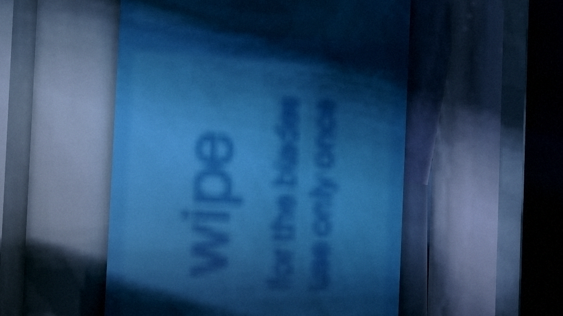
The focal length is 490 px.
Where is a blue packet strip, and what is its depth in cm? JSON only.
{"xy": [310, 140], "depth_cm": 8.5}
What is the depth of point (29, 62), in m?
0.085
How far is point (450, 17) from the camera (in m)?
0.095
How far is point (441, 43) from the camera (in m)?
0.092
